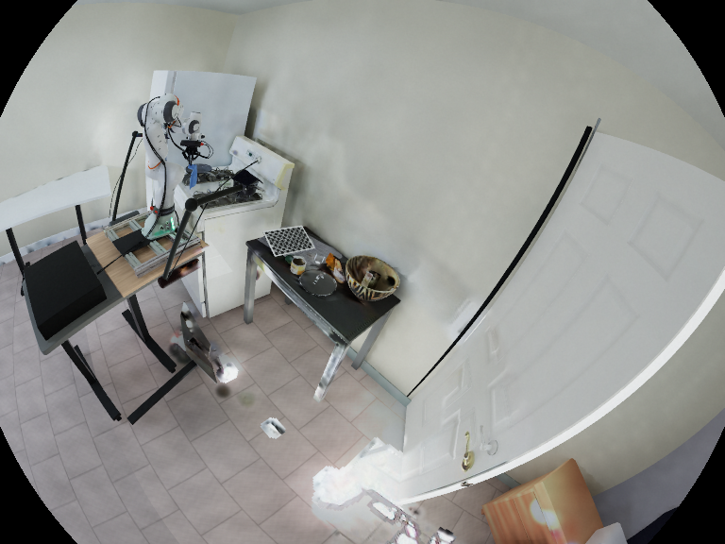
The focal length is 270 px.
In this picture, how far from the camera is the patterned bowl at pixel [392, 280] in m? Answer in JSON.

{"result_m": 1.53}

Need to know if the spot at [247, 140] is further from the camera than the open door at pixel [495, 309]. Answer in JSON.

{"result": true}

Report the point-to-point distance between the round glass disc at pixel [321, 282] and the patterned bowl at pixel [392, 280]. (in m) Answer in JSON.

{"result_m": 0.40}

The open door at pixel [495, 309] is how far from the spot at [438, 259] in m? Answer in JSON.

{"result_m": 0.39}

